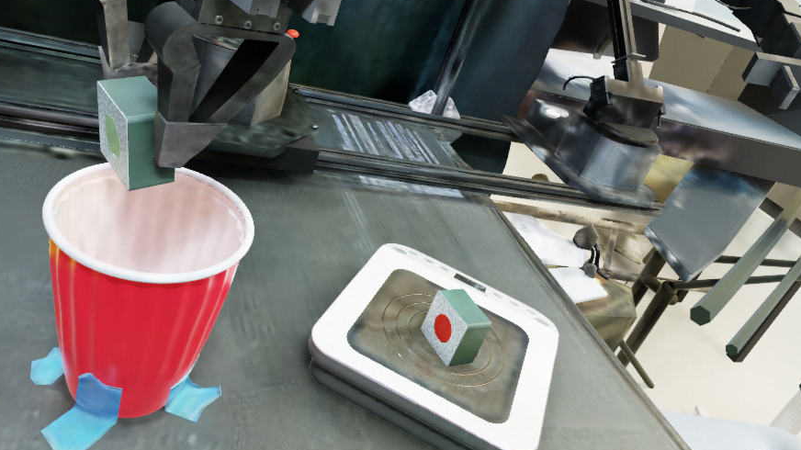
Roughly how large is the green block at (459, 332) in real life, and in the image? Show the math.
Real size ≈ 4.4 cm
Edges: (433, 301), (476, 353)
Size in pixels = sqrt((476 - 433)^2 + (353 - 301)^2) = 67 px
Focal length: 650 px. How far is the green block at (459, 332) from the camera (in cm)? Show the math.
Depth = focal length * real size / size in pixels = 650 * 4.4 / 67 = 42.7 cm
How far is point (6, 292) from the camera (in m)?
0.399
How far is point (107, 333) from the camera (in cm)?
30.5
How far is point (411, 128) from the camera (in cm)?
87.7
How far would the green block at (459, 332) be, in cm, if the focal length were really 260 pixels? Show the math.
Depth = focal length * real size / size in pixels = 260 * 4.4 / 67 = 17.1 cm
